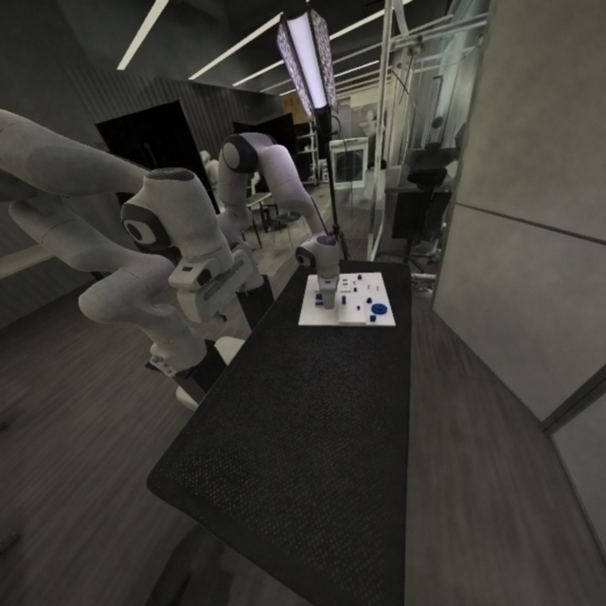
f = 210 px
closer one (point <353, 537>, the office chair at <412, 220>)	point <353, 537>
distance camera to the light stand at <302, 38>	45.2 cm
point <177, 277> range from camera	37.6 cm
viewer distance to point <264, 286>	117.2 cm
